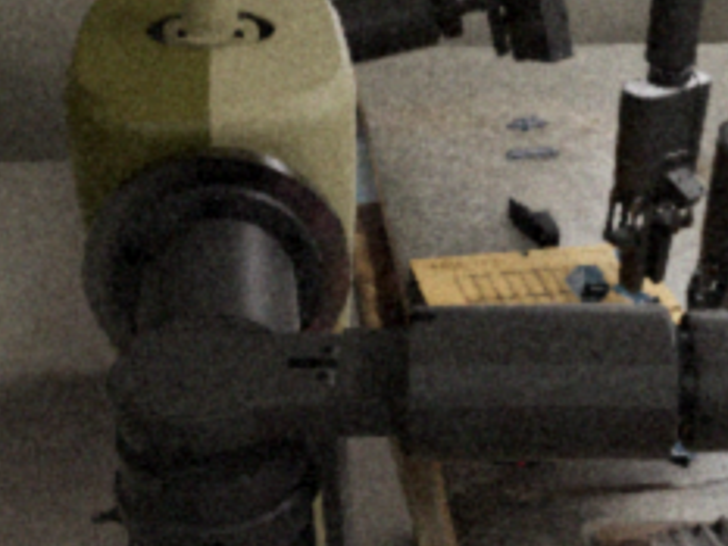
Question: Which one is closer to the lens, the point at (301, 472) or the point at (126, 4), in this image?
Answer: the point at (301, 472)

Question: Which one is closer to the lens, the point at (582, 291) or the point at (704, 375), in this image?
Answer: the point at (704, 375)

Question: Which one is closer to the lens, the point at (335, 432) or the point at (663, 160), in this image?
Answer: the point at (335, 432)

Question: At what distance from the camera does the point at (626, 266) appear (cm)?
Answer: 114.1 cm

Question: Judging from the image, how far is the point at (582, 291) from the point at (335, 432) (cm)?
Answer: 67.7 cm

